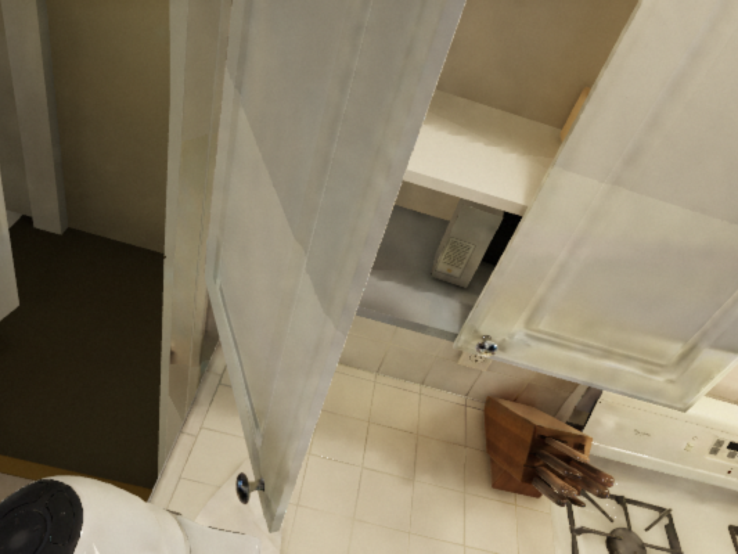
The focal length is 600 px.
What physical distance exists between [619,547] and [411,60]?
1289mm

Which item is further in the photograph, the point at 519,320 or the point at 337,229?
the point at 519,320

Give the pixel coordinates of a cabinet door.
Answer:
[305,179]

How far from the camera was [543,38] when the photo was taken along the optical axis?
2.839 ft

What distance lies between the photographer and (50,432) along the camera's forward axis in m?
2.063

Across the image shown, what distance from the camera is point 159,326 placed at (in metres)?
2.492

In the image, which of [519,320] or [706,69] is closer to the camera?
[706,69]

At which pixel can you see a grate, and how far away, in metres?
(662,514), 1.318 metres

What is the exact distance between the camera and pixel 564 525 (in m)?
1.262

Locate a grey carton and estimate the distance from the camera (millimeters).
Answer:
[474, 222], 887 millimeters

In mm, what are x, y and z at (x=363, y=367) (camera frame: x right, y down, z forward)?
(-13, 211, 1405)

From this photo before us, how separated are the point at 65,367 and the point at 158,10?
1.312m

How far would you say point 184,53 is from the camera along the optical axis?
989 millimetres

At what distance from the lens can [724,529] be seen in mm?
1358

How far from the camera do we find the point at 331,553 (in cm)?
109.0

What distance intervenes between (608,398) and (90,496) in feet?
3.546

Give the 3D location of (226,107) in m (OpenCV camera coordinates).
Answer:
(-0.153, -0.182, 0.651)

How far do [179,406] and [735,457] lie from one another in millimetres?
1322

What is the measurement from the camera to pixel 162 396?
5.341 feet

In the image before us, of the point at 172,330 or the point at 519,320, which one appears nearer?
the point at 519,320
